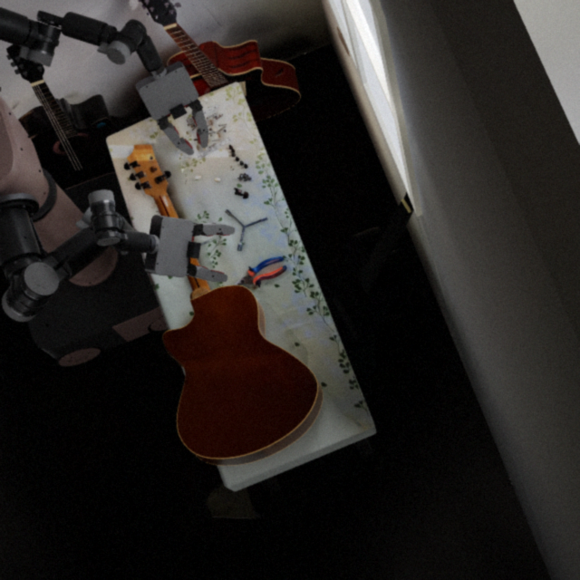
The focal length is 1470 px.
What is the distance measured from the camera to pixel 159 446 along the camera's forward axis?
4.663 metres

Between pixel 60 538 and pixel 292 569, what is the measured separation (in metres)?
0.748

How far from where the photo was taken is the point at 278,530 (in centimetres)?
453.7

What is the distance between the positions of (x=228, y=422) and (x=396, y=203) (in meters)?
1.220

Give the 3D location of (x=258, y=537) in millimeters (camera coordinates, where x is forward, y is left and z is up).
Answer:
(4540, 97, -768)

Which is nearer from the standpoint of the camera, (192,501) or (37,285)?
(37,285)

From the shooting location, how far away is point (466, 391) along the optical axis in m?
4.567

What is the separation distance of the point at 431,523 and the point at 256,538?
0.543 meters

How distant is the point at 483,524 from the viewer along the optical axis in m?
4.452

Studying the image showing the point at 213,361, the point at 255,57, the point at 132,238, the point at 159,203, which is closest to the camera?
the point at 132,238

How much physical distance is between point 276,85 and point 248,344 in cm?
106.1

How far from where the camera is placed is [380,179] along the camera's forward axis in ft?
15.718

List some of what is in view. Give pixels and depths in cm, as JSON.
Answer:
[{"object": "wooden guitar", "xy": [232, 419], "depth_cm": 384.8}]

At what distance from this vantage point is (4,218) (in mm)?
3594

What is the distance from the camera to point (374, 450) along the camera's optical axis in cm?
455.9

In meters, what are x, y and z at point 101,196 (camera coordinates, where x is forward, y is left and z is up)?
(3.463, 0.446, 0.222)

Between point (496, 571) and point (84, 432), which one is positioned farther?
point (84, 432)

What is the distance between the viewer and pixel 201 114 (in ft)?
13.458
